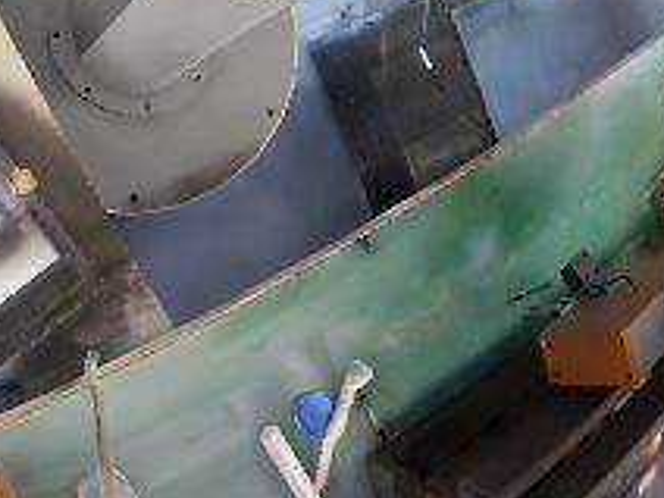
How far is point (142, 374) from point (148, 258)? Measure in m.
I'd say 0.785 metres.
Estimate the camera's range to point (314, 346). Measure in m.
Somewhere near 0.521 metres.
Along the viewing direction, how far away is point (186, 245)? Measure in m.
Close to 1.235 metres.
